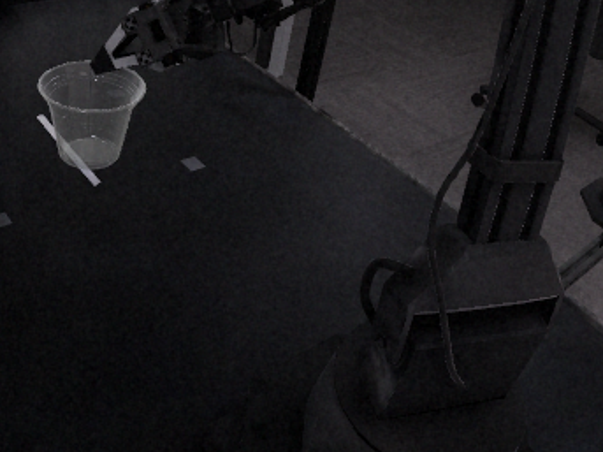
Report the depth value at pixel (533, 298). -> The camera sees pixel (533, 298) at a depth of 34.3 cm.
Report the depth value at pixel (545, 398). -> The camera sees pixel (545, 398) at a depth of 54.9 cm.
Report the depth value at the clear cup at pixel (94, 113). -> The camera sees the clear cup at pixel (94, 113) at a depth of 53.2 cm.
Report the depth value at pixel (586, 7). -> The camera sees pixel (586, 7) at a depth of 27.6 cm.
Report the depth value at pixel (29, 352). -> The camera sees pixel (29, 352) at a depth of 47.3 cm.
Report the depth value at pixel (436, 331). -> The camera sees pixel (436, 331) at a depth of 33.6 cm.
